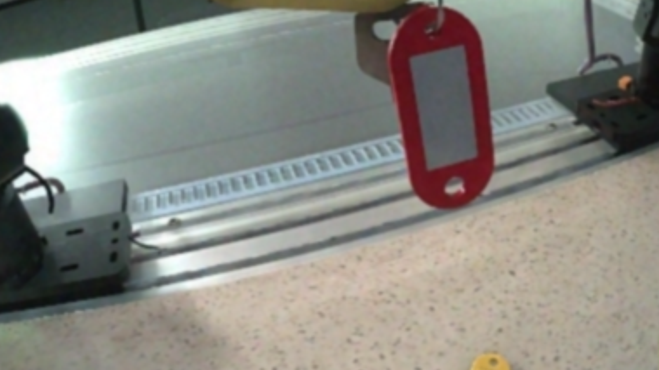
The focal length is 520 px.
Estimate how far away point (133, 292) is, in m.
0.338
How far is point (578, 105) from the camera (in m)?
0.451
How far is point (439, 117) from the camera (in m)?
0.116
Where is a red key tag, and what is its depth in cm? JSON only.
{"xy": [439, 91], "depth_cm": 11.4}
